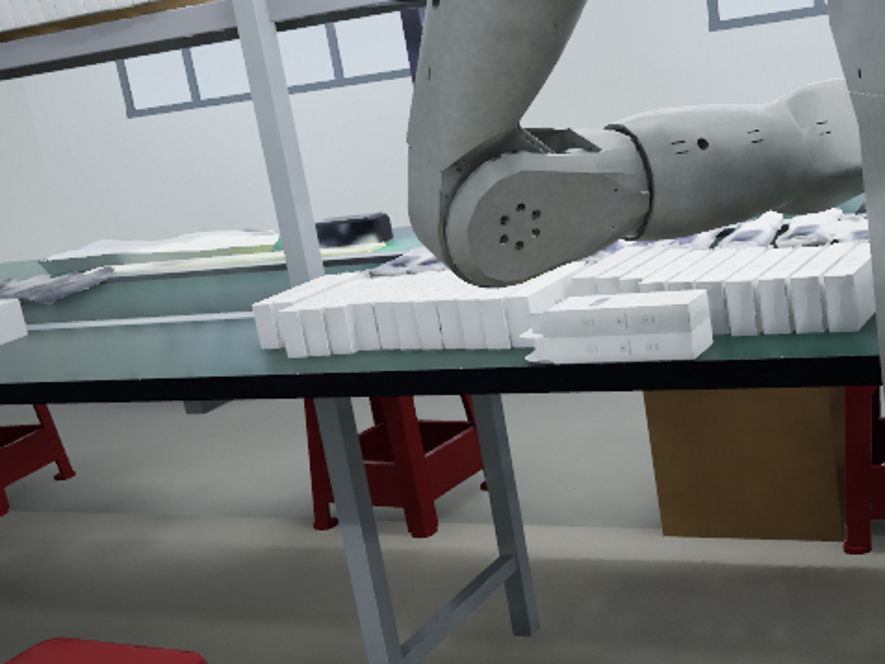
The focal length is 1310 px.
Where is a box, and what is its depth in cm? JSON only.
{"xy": [470, 338], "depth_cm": 152.4}
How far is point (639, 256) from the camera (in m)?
1.61
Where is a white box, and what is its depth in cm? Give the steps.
Pixel: (605, 308)
Edge pixels: (530, 320), (708, 310)
Apparent size = sqrt((708 - 530)^2 + (320 - 310)^2) = 178 px
Actual size: about 19.0 cm
Distance from the camera = focal length * actual size / apparent size = 1310 * 19.0 / 178 = 139.8 cm
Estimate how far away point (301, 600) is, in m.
2.82
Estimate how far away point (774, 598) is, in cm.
248.1
